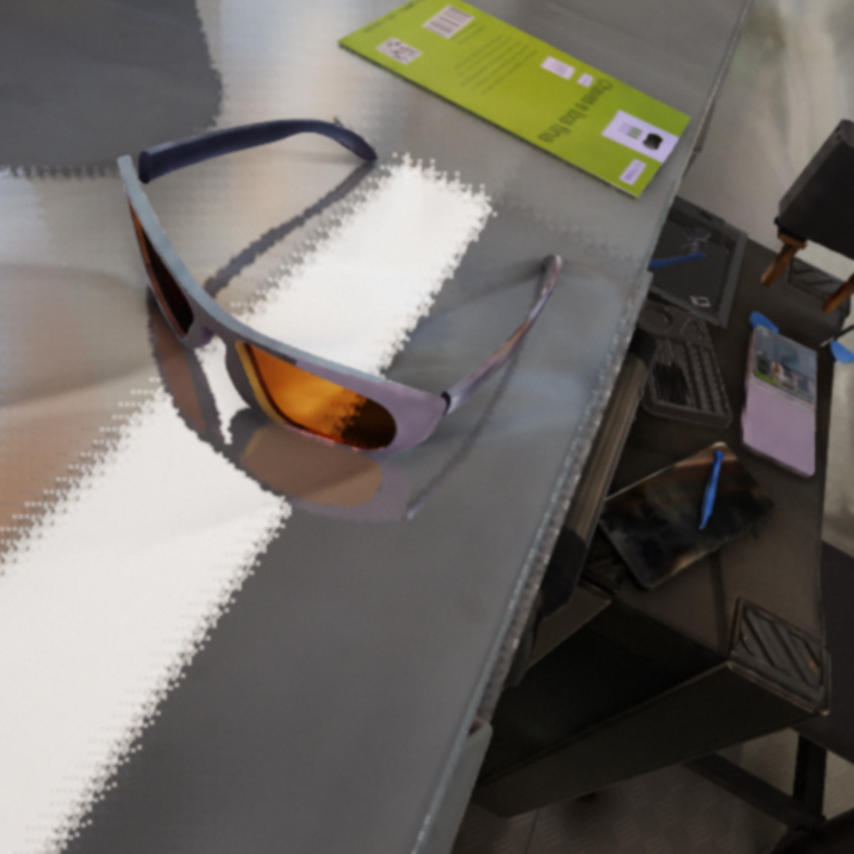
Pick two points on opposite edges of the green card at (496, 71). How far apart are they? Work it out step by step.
Real span ≈ 19.4 cm
Edges: (385, 14), (666, 158)
Span in pixels = √((666 - 385)² + (158 - 14)²) = 316 px
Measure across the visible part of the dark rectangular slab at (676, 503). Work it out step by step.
Real span ≈ 7.6 cm
Edges: (657, 472), (708, 554)
Span in pixels = √((708 - 657)² + (554 - 472)²) = 97 px
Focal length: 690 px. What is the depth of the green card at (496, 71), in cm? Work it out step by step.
Depth = focal length · real span / span in pixels = 690 · 19.4 / 316 = 42.4 cm
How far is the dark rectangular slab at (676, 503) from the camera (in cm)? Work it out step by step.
Depth = focal length · real span / span in pixels = 690 · 7.6 / 97 = 54.1 cm
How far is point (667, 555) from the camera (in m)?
0.525
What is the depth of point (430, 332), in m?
0.282
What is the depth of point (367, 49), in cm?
39.5
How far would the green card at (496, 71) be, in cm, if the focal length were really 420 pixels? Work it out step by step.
Depth = focal length · real span / span in pixels = 420 · 19.4 / 316 = 25.8 cm
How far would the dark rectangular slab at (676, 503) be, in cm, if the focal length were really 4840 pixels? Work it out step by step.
Depth = focal length · real span / span in pixels = 4840 · 7.6 / 97 = 379.2 cm
